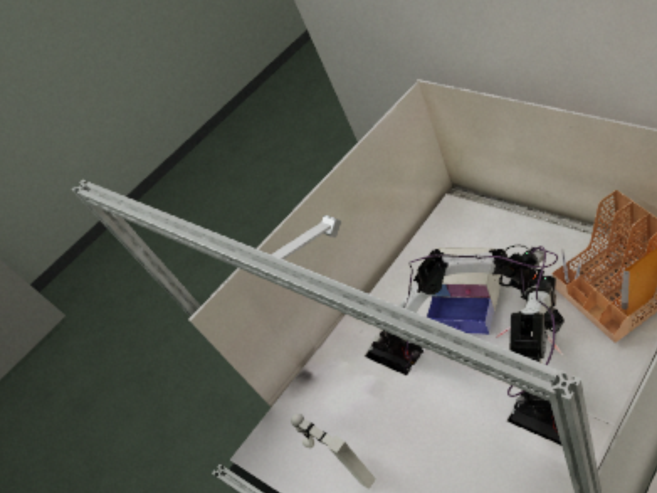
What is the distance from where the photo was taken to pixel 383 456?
215.9cm

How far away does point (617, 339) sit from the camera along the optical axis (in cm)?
208.6

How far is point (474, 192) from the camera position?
2.837 metres

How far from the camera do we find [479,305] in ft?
7.912

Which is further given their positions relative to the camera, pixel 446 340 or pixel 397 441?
pixel 397 441

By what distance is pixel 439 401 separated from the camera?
2.213 meters

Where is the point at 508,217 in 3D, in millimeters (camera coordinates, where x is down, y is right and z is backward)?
(-120, 726, -2649)

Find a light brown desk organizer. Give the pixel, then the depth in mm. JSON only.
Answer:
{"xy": [604, 317], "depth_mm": 2128}

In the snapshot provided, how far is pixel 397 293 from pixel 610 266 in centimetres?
82.5

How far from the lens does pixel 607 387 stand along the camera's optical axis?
200.2 cm

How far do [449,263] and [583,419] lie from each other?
1.127 metres

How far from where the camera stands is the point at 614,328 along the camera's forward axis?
2128 mm

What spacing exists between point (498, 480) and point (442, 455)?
20.4cm

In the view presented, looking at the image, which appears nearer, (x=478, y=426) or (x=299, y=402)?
(x=478, y=426)

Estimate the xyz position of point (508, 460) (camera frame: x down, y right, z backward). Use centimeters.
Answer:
(66.3, 54.9, -197.8)

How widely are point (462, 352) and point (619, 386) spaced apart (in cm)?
118.7

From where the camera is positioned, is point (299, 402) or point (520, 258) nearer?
point (520, 258)

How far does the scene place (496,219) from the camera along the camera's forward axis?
8.752 feet
